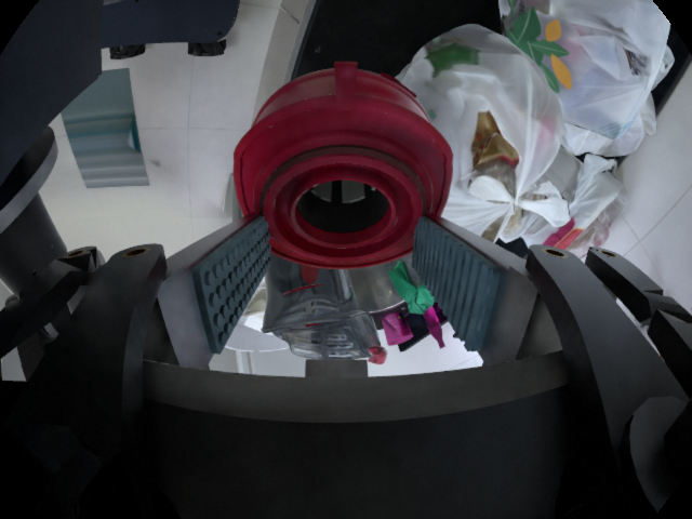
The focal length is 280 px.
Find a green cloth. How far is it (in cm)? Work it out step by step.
Location: (404, 288)
Opposite edges: (392, 267), (426, 310)
Apparent size = √((426 - 392)² + (310 - 267)²) = 55 px
Actual size ≈ 17.5 cm
Depth = focal length × actual size / apparent size = 280 × 17.5 / 55 = 89.1 cm
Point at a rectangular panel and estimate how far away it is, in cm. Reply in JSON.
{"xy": [112, 148], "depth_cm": 89.7}
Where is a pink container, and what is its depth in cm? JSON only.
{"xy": [399, 325], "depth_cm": 90.9}
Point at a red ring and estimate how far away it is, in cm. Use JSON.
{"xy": [335, 203], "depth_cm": 13.2}
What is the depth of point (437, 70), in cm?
16.8
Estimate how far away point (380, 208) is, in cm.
11.8
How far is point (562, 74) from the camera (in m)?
0.168
